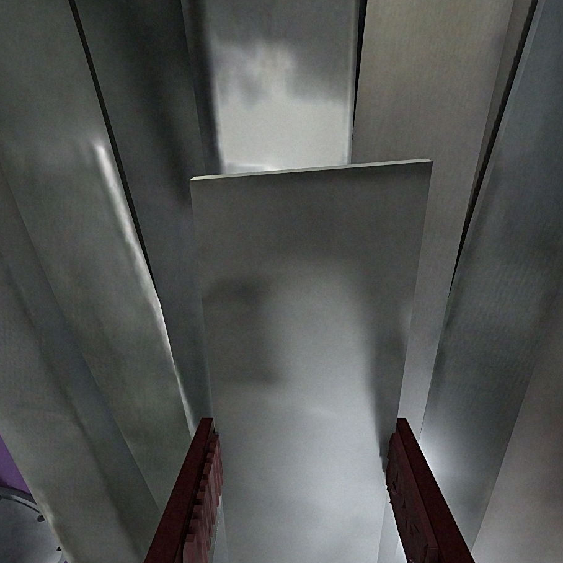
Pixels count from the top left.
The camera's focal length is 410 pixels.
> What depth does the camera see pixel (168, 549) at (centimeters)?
about 9.1 cm
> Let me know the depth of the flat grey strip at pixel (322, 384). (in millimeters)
about 118 mm
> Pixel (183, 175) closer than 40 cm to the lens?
yes
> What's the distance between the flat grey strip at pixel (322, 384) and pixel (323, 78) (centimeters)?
about 9.6 cm
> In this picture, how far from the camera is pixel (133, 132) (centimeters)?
about 16.6 cm
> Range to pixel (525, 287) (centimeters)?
about 18.7 cm
